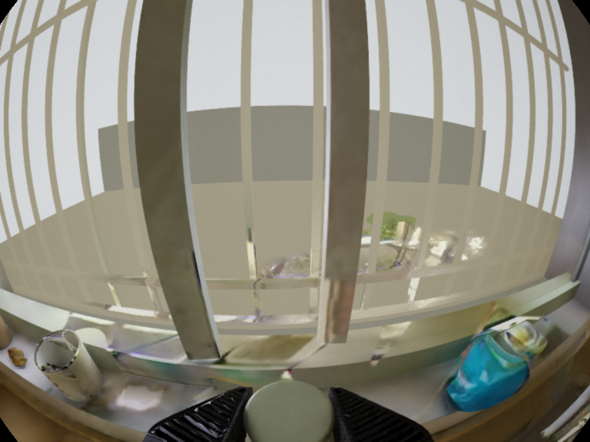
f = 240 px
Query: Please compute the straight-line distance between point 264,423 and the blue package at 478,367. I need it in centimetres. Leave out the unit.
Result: 33.9
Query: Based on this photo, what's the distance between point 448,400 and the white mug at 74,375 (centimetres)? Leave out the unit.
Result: 53.5
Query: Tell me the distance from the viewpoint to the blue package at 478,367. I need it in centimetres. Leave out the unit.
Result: 23.1
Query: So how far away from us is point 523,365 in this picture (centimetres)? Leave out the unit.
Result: 21.2
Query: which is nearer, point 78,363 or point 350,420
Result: point 350,420
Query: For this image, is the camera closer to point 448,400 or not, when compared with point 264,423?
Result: No.
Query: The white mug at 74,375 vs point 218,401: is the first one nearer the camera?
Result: No.
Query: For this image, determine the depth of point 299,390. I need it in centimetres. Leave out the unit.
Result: 8.4
